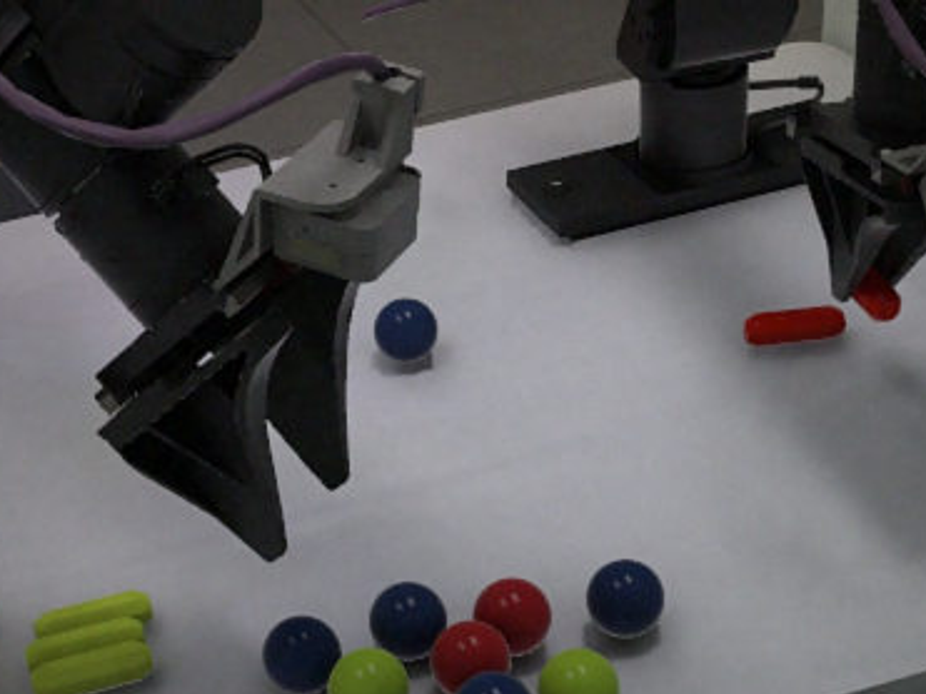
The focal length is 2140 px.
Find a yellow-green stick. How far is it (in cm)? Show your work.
Position in the image: (133, 605)
Edge pixels: (35, 620), (151, 606)
Size in pixels = √((151 - 35)² + (620 - 606)²) = 117 px
True size ≈ 5.1 cm
Depth = focal length × true size / size in pixels = 2140 × 5.1 / 117 = 93.3 cm
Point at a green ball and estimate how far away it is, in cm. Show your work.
Position in the image: (580, 675)
Edge pixels: (536, 690), (620, 690)
Size in pixels = 620 - 536 = 84 px
True size ≈ 3.4 cm
Depth = focal length × true size / size in pixels = 2140 × 3.4 / 84 = 86.6 cm
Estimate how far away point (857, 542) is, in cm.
97.3
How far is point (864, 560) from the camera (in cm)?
96.2
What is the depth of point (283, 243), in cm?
75.1
